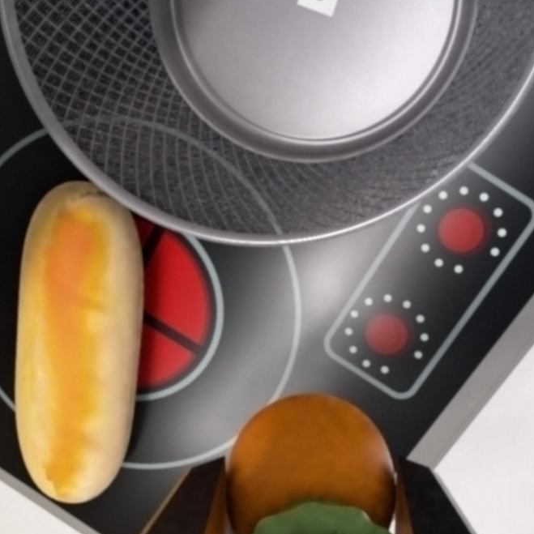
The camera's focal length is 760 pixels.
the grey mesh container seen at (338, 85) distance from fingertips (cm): 11.4
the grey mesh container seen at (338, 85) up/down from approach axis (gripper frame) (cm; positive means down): -9.0
